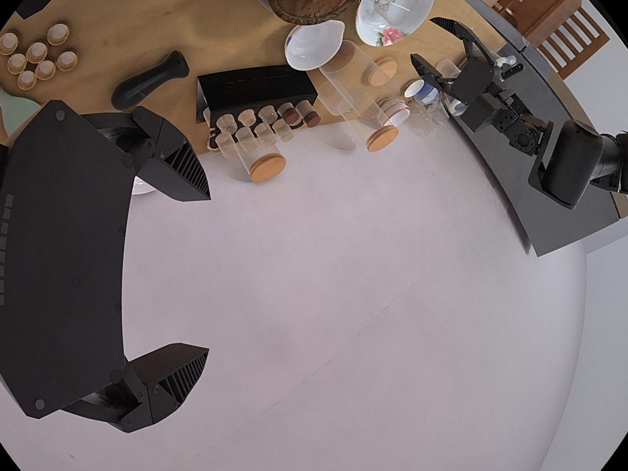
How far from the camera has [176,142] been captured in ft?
0.374

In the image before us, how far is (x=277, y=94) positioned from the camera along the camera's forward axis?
401 mm

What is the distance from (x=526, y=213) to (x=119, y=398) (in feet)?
4.564

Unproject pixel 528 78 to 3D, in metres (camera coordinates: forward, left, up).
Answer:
(0.657, -0.892, 0.654)

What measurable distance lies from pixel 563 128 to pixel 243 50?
0.514 metres

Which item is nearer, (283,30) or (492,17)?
(283,30)

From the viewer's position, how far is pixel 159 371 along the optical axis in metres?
0.097

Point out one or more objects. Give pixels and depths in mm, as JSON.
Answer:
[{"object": "black pestle", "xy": [155, 78], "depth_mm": 261}, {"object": "tall open glass jar", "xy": [358, 89], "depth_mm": 409}, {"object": "small white spouted bowl", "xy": [318, 52], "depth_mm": 409}, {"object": "clear plastic cone", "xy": [391, 12], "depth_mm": 325}]

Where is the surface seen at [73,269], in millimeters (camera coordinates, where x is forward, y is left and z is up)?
(46, 64, -9)

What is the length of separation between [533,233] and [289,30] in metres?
1.284

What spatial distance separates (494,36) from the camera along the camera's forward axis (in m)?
0.571

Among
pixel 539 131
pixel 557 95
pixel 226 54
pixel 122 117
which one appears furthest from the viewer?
pixel 557 95

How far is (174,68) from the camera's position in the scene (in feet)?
0.866

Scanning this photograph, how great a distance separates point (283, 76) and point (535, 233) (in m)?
1.252

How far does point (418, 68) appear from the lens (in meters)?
0.355

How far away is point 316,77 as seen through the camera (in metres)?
0.502

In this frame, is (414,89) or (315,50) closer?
(315,50)

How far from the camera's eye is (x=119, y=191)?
0.065 m
